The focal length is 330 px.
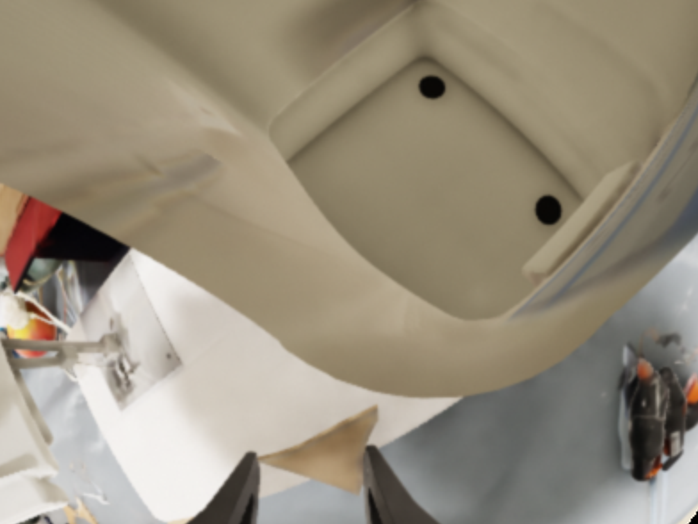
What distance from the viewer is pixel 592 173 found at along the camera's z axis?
14.1cm

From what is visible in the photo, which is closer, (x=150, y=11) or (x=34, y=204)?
(x=150, y=11)

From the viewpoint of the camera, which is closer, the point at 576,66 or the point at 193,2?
the point at 193,2

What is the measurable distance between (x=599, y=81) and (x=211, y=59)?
15.5 centimetres

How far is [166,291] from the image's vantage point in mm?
160

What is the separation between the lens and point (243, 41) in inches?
3.72

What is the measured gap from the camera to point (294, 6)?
0.093m

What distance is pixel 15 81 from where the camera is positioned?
13 millimetres

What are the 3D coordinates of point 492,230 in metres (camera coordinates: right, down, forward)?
(0.085, -0.017, 0.179)

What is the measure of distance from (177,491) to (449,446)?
0.586ft

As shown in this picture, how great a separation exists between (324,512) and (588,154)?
29.1 centimetres

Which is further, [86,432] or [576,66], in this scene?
[86,432]

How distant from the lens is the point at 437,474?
0.186m

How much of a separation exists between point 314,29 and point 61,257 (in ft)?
0.885

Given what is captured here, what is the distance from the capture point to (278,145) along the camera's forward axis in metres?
0.190

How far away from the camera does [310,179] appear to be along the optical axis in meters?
0.205

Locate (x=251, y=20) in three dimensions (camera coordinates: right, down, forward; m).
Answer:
(-0.033, -0.084, 0.088)
